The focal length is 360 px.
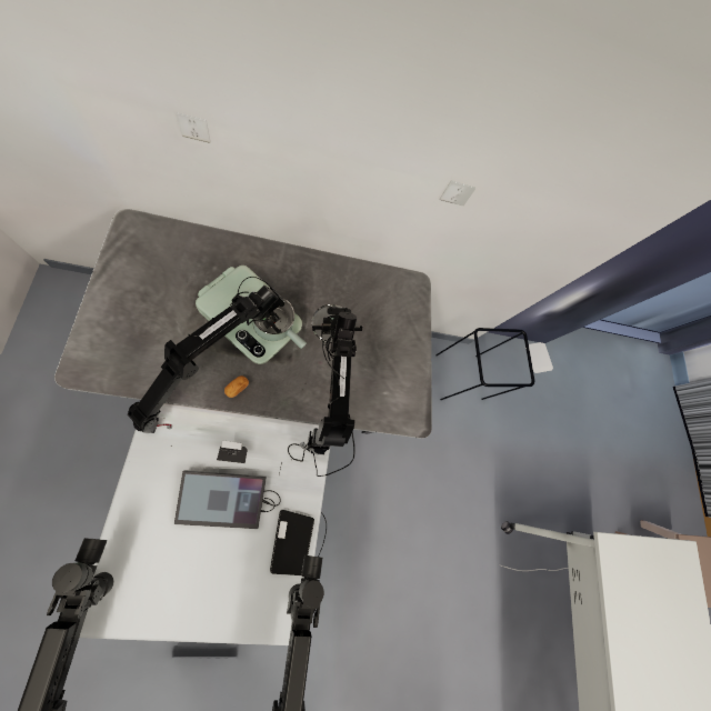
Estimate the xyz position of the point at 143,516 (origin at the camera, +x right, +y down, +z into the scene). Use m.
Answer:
(-0.699, 0.530, 1.192)

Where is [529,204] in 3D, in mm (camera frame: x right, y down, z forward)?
(613, -530, 1271)

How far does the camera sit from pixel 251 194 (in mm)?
1359

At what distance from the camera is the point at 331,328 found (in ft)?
3.896

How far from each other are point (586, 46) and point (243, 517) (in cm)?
159.5

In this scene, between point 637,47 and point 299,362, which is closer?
point 637,47

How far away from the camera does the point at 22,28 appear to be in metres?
0.884

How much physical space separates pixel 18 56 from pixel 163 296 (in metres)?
0.741

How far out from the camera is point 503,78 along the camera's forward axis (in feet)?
2.905

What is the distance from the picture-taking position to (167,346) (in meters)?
1.012

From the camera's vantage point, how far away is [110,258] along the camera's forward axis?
1419 mm

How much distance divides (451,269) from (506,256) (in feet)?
0.801

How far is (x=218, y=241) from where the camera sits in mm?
1543

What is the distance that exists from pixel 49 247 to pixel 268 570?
1938mm

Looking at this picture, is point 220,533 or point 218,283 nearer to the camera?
point 220,533

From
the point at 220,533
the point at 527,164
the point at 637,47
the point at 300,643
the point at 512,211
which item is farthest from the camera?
the point at 512,211

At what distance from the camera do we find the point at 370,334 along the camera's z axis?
158.6 centimetres
